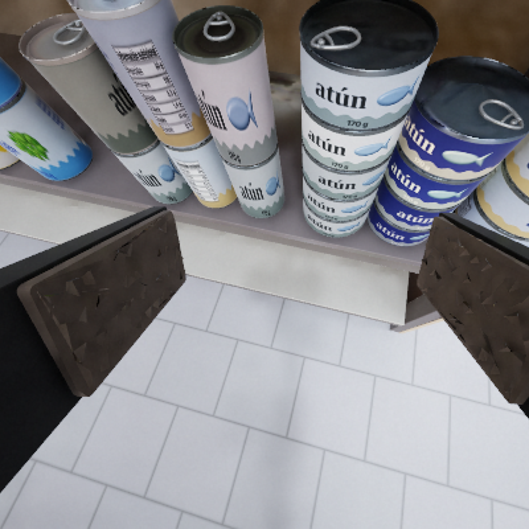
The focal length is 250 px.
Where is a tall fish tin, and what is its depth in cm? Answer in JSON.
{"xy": [230, 111], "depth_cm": 18.7}
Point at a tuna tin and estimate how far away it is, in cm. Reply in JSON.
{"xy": [372, 64], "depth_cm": 14.4}
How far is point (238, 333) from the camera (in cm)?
72.9
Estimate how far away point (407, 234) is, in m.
0.28
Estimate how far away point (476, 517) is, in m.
0.57
